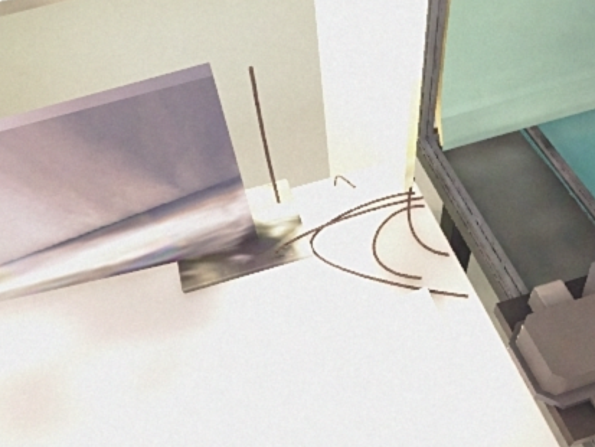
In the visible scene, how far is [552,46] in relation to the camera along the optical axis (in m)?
0.851

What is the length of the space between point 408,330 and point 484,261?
157 millimetres

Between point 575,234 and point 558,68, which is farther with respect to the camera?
point 558,68

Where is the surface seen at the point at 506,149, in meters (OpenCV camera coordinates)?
(0.342, -0.121, 0.939)

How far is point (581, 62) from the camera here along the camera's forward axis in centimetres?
88.7

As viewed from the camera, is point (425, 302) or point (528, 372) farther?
point (425, 302)

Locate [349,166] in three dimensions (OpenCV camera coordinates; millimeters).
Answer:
(119, -129, 1310)

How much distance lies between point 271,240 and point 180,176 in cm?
21.5

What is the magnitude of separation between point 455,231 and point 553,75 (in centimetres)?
31.1

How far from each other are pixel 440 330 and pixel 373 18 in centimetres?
45.2

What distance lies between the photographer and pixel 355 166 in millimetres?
1248

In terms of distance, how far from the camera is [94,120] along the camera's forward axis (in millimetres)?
598

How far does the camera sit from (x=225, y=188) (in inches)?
29.53

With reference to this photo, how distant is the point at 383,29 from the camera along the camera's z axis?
80.5cm

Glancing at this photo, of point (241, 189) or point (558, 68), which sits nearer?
point (241, 189)

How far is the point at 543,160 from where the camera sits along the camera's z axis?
0.915 metres

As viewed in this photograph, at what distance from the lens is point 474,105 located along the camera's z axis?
89.0 cm
